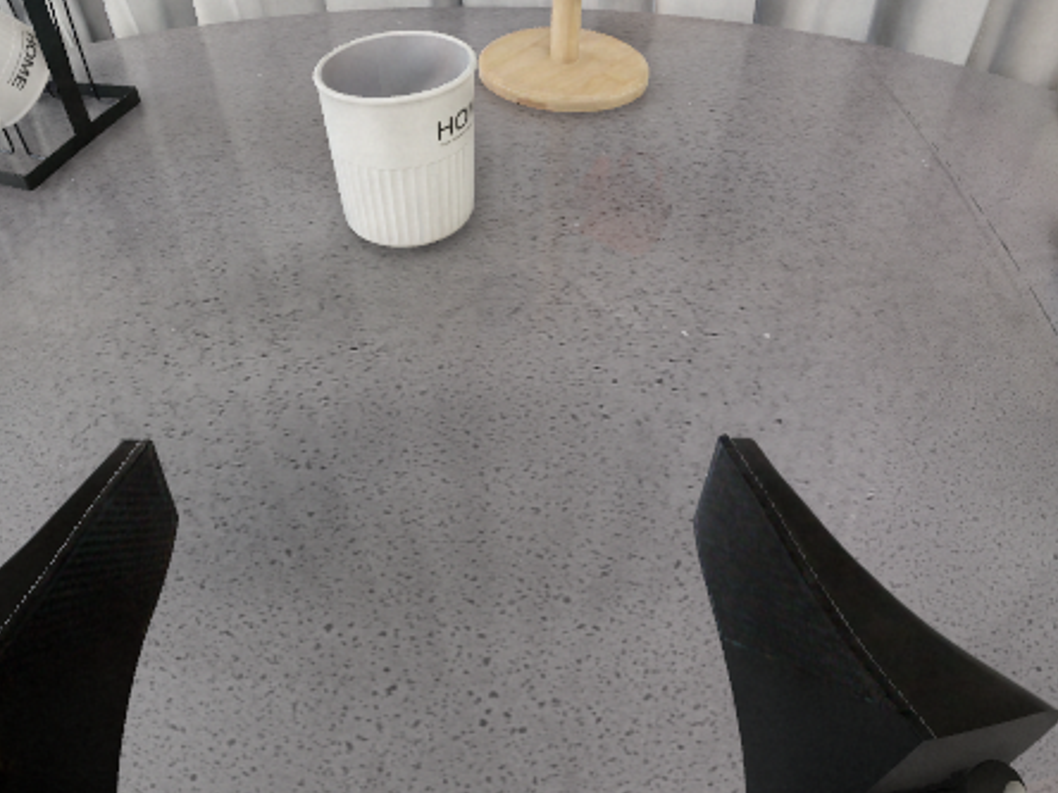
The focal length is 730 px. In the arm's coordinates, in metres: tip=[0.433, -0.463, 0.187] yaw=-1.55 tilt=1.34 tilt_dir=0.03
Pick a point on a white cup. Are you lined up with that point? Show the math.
White cup: pixel (411, 82)
Where the gripper would land if lowered straight down: (463, 711)
Error right in the picture ≈ -0.028 m
Error up in the picture ≈ 0.317 m
Picture right, in the arm's axes = (cos(yaw), sin(yaw)) = (cos(-1.55), sin(-1.55)) = (0.021, -1.000)
Picture up, in the arm's axes = (-sin(yaw), cos(yaw)) = (1.000, 0.021)
Move = error right × picture right + error up × picture up = -0.028 × (0.021, -1.000) + 0.317 × (1.000, 0.021) = (0.316, 0.035) m
New position = tip + move = (0.433, -0.463) + (0.316, 0.035) = (0.749, -0.428) m
Length of the move = √(0.316² + 0.035²) = 0.318 m
Lined up (within 0.02 m)? 0.318 ≥ 0.02, so no
